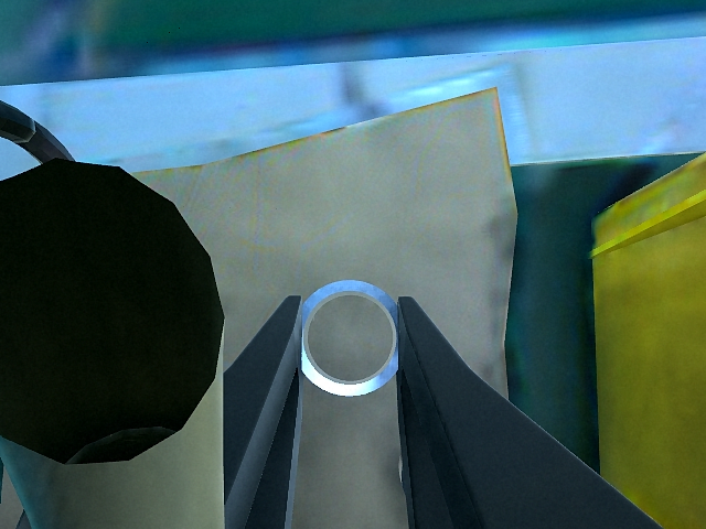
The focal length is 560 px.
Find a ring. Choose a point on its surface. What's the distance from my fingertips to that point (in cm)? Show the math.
Where the fingertips would meet: pixel (349, 317), depth ≈ 11.9 cm
Ring: pixel (329, 290), depth ≈ 11.7 cm
Forward = object depth - fingertip depth = 11.7 - 11.9 = -0.2 cm
Right of the fingertips ≈ -0.4 cm
Down from the fingertips ≈ -0.6 cm
Distance = sqrt(forward^2 + right^2 + down^2) = sqrt((-0.2)^2 + (-0.4)^2 + (-0.6)^2) = 0.7 cm
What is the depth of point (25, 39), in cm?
19.5
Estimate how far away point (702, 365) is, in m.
0.114
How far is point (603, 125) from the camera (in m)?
0.175
